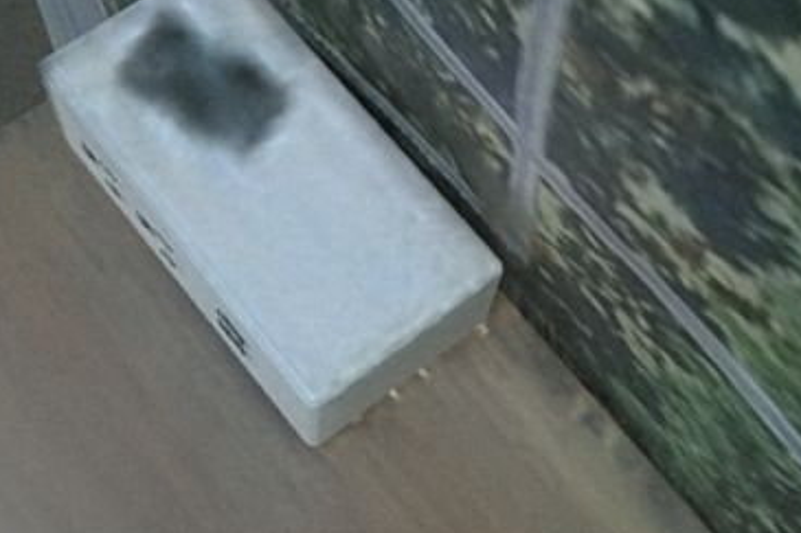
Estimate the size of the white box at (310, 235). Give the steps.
Actual size ≈ 14.4 cm
Edge pixels: (129, 6), (417, 370)
Size in the image = √((417 - 129)² + (370 - 6)²) = 464 px
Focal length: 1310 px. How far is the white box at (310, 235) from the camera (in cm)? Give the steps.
Depth = focal length · actual size / size in the image = 1310 · 14.4 / 464 = 40.7 cm
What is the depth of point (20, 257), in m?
0.43
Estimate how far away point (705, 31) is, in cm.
23.2
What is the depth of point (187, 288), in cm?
41.2
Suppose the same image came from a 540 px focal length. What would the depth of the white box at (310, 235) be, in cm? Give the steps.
Depth = focal length · actual size / size in the image = 540 · 14.4 / 464 = 16.8 cm
